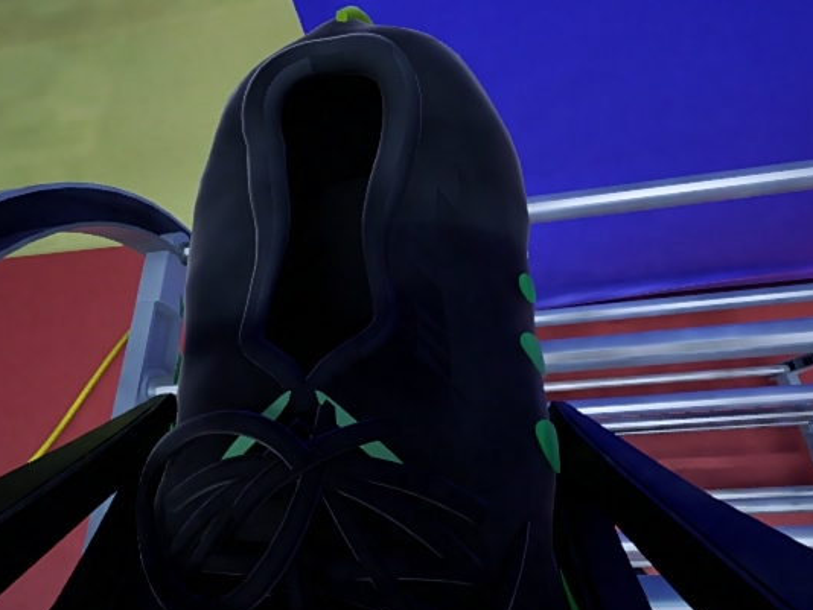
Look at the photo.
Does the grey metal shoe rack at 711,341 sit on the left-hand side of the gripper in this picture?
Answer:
nope
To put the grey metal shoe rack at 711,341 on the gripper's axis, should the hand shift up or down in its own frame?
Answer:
down
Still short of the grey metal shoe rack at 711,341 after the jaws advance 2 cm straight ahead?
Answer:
yep
